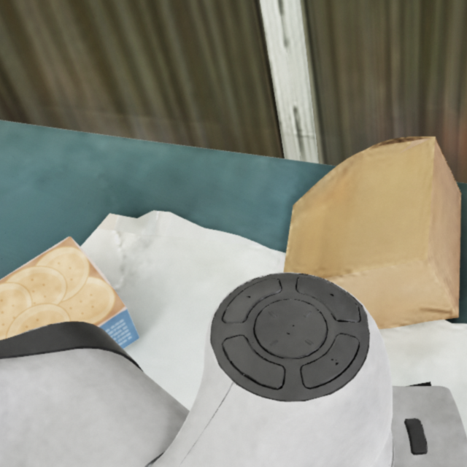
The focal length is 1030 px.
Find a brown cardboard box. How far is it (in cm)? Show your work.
Location: (391, 201)
Edges: (289, 230), (460, 233)
Apparent size = √((460 − 289)² + (233 − 230)²) = 171 px
Actual size ≈ 14.4 cm
Depth = focal length × actual size / apparent size = 1030 × 14.4 / 171 = 86.7 cm
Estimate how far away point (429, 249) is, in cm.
79.8
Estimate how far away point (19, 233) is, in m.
0.904
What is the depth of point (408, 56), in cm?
114.8
